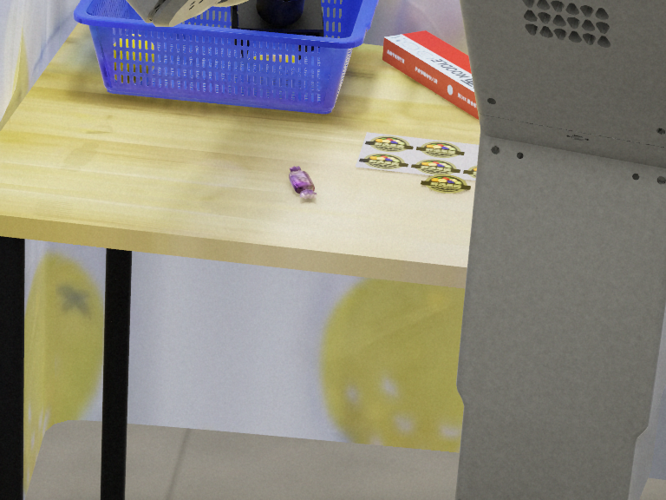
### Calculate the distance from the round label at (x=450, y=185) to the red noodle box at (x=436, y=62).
31 centimeters.

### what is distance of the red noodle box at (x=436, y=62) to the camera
295 centimeters.

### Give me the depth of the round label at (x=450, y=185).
269 centimeters.

